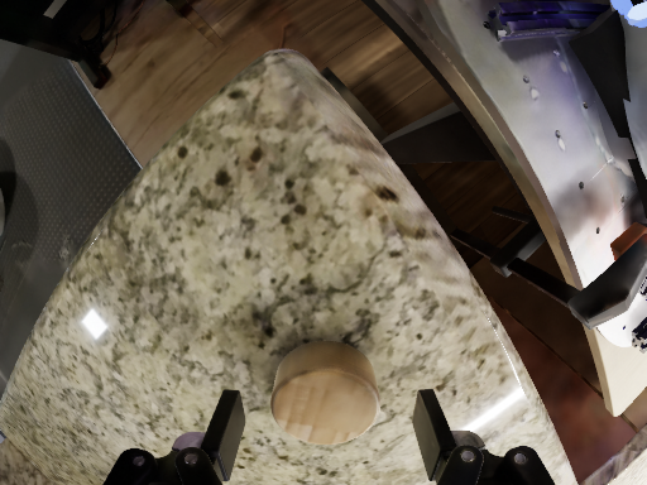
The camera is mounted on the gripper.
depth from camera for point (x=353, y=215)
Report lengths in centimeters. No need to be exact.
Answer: 13 cm
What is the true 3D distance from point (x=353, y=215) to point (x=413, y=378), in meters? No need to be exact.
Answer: 0.09 m
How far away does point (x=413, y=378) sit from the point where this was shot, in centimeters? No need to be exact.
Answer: 15 cm
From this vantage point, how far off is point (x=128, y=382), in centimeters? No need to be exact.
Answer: 15 cm
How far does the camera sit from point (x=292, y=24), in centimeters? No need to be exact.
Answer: 91 cm
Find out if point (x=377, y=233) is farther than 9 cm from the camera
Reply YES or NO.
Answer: YES
